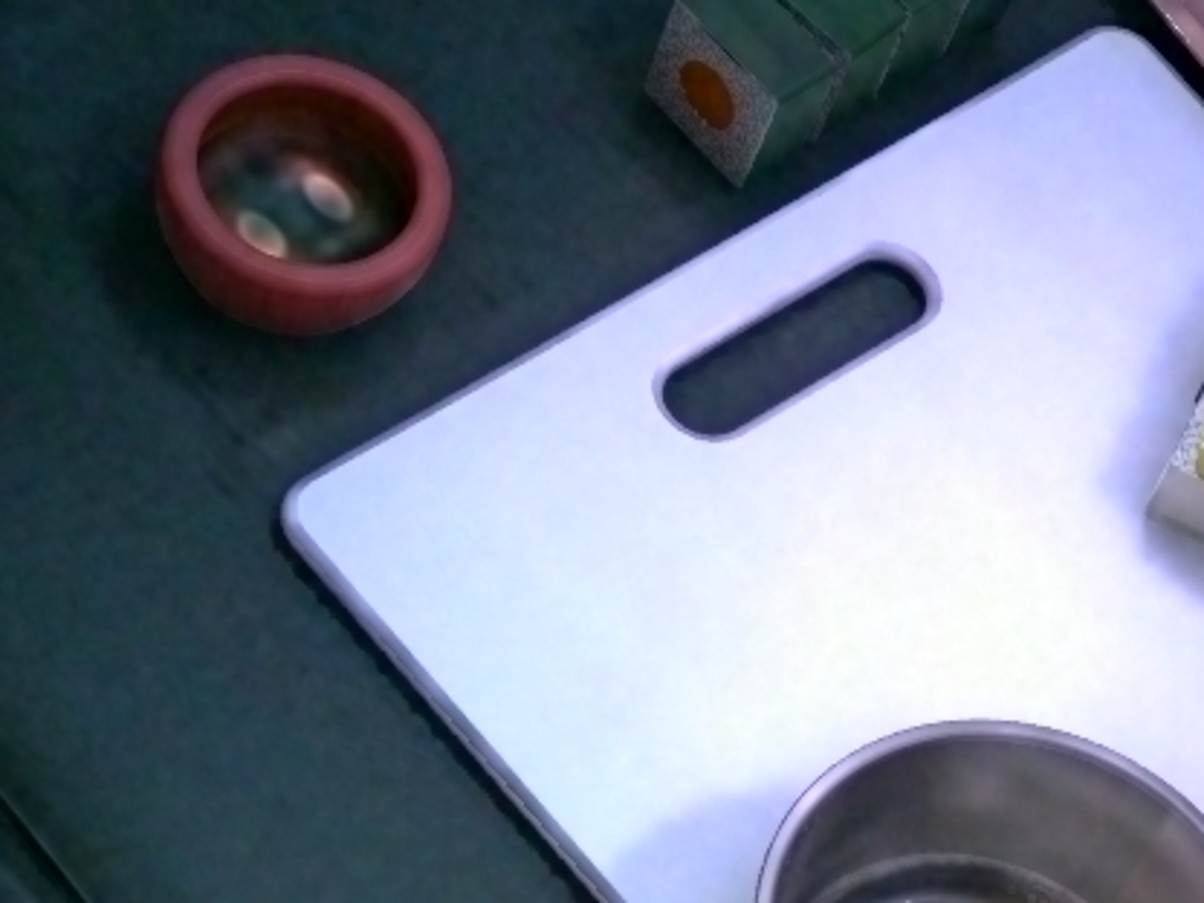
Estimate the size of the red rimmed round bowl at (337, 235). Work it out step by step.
Physical size ≈ 6.9 cm
Edge pixels: (156, 195), (450, 195)
Size in pixels = 450 - 156 = 294 px
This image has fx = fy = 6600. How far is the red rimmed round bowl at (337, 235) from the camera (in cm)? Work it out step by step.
Distance = focal length * physical size / size in pixels = 6600 * 6.9 / 294 = 154.9 cm
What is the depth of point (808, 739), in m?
1.521
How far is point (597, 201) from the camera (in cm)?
159.4
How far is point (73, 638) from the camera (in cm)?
149.2
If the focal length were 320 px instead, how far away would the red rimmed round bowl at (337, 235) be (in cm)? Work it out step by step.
Distance = focal length * physical size / size in pixels = 320 * 6.9 / 294 = 7.5 cm
